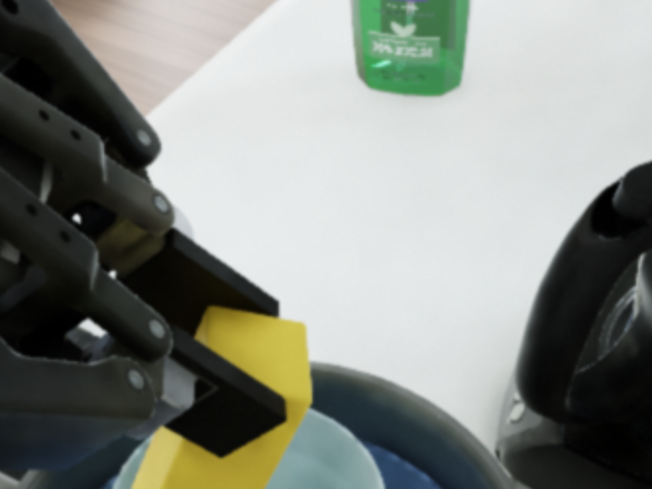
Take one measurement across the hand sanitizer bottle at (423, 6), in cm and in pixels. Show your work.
Real span ≈ 7.3 cm
Endpoints: (350, 6), (472, 6)
Span in the image = 472 - 350 = 122 px
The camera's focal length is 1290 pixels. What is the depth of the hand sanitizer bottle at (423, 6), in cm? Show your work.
Distance from the camera = focal length · real span / span in the image = 1290 · 7.3 / 122 = 77.2 cm
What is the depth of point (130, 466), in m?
0.427
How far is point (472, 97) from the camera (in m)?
0.802
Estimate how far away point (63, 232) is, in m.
0.262
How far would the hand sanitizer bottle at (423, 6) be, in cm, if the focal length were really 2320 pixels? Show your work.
Distance from the camera = focal length · real span / span in the image = 2320 · 7.3 / 122 = 138.8 cm
